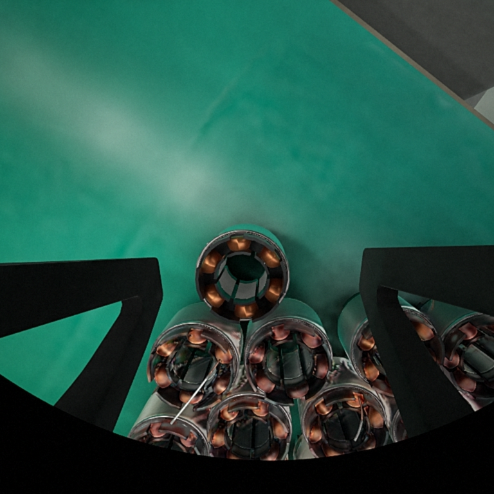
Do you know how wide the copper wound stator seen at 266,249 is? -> 4.5 centimeters.
